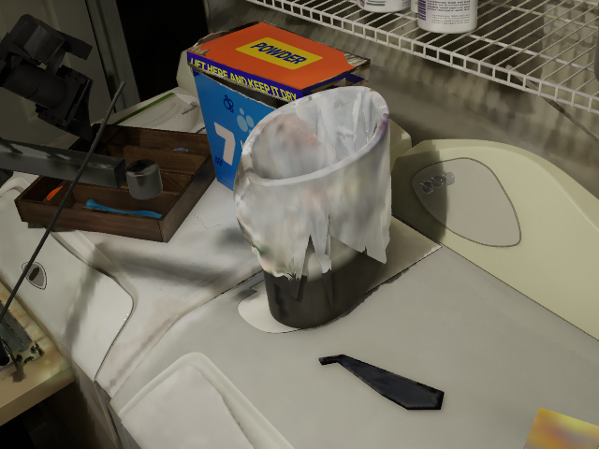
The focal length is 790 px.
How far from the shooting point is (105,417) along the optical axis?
52.08 inches

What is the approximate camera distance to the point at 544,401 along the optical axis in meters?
1.03

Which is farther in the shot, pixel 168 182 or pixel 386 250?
pixel 168 182

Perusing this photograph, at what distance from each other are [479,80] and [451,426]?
85.2 cm

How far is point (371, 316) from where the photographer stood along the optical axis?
3.885 feet

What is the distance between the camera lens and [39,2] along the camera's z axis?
271.6cm

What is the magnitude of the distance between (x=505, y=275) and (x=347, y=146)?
31.6 cm

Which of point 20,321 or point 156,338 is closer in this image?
point 156,338

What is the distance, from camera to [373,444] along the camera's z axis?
39.29 inches

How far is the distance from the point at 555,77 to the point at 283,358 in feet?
2.56

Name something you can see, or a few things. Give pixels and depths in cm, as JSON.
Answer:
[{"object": "bin", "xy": [300, 219], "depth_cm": 104.7}, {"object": "dark flat tapered slab", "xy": [385, 385], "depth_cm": 106.9}]

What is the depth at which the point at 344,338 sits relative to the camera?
1.15 m

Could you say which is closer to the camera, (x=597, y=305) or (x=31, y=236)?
(x=597, y=305)

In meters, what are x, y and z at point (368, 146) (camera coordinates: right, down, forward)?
(0.092, -0.105, 1.059)

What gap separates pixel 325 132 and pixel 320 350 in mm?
334

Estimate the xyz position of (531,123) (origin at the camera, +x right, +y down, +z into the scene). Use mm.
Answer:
(465, -204, 1584)

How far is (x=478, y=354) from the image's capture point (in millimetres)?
1104

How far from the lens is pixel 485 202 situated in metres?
1.24
